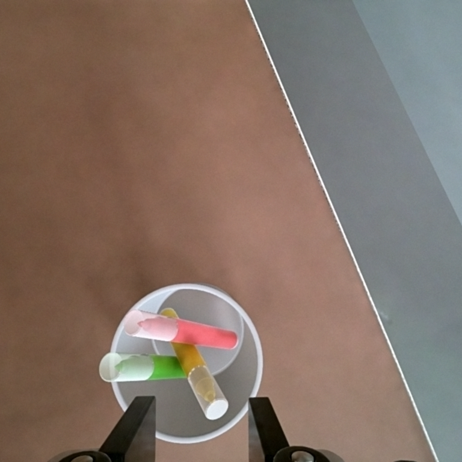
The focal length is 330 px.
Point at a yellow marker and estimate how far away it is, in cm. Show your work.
Position in the image: (195, 373)
Edges: (188, 382), (210, 371)
Size in pixels = √((210 − 188)² + (382 − 371)²) = 25 px
Real size ≈ 1.5 cm
Depth = focal length × real size / size in pixels = 330 × 1.5 / 25 = 19.8 cm
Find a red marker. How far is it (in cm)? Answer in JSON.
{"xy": [213, 336], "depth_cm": 23.8}
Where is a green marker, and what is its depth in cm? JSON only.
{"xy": [159, 364], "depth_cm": 20.2}
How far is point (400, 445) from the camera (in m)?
0.276
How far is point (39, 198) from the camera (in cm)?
30.1
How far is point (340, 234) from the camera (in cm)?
29.7
